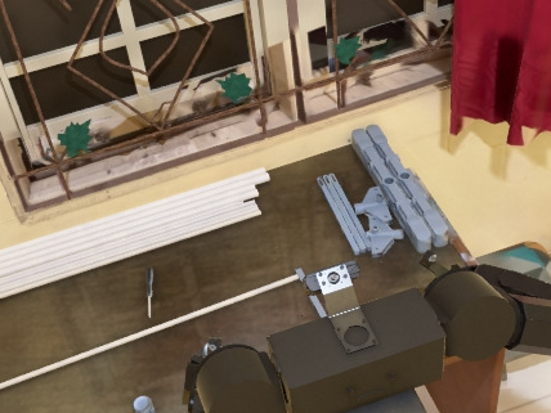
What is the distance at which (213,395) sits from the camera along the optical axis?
144.7 centimetres

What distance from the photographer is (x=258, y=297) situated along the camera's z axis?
87.35 inches

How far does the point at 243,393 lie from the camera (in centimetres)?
144.8

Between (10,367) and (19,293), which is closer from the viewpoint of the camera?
(10,367)

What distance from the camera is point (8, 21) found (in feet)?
6.51

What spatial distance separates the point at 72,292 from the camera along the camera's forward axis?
2.28 m

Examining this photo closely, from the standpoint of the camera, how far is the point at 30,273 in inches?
91.39

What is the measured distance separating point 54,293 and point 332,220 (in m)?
0.71

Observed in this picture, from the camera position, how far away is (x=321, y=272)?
1.52 meters

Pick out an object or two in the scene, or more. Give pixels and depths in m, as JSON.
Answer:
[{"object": "gray base bar", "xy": [419, 230], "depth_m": 2.256}, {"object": "thick white tube", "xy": [74, 237], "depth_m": 2.383}, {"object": "gray joint plate", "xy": [385, 233], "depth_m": 2.289}, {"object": "gray flat bar", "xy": [359, 243], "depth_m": 2.287}]

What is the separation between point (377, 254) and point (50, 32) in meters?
0.91

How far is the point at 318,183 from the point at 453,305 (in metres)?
0.98

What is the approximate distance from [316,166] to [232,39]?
42.5 cm

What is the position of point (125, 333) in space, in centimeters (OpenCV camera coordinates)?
(-34.7, 29.5, 217.9)

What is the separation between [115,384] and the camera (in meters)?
2.08

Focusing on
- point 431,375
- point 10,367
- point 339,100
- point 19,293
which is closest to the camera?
point 431,375

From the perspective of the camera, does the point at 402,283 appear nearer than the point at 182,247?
Yes

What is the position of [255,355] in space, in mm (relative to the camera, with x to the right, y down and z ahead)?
(-32, 240, 1516)
